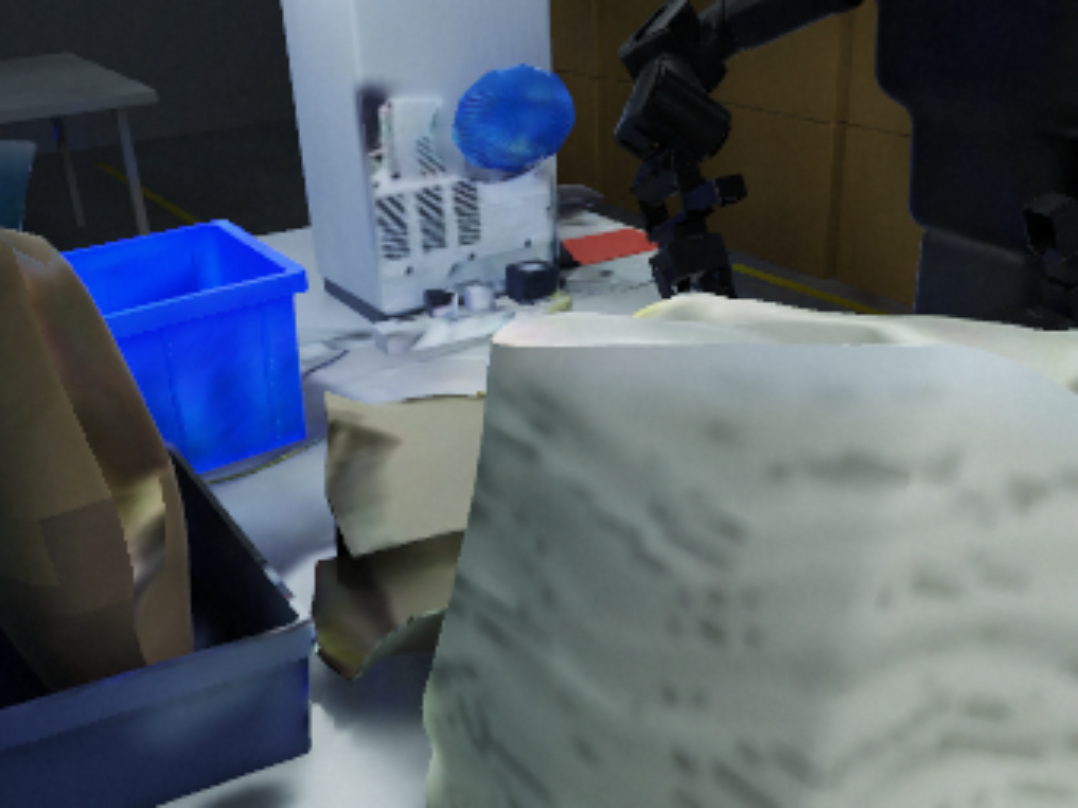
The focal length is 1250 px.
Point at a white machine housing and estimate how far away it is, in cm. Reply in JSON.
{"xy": [392, 49], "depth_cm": 163.0}
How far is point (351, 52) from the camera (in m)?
1.623
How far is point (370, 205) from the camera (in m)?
1.714
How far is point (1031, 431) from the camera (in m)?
0.573
